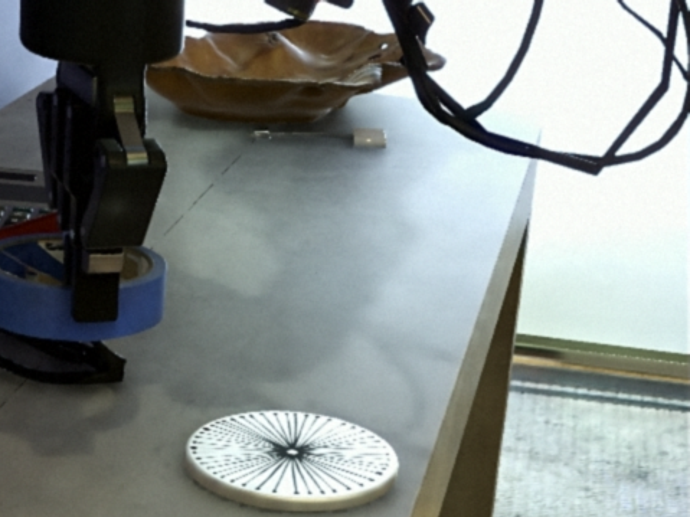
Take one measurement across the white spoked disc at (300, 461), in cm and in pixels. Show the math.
Actual span: about 10.4 cm
Edge pixels: (184, 461), (397, 461)
Span in pixels = 397 - 184 = 213 px
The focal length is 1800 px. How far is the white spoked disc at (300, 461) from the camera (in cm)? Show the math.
Depth = focal length * actual span / span in pixels = 1800 * 10.4 / 213 = 87.9 cm
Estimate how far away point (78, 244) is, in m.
0.826
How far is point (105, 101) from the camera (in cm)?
78.2
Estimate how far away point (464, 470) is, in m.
1.720
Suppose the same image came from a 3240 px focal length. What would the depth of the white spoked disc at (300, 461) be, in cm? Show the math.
Depth = focal length * actual span / span in pixels = 3240 * 10.4 / 213 = 158.2 cm
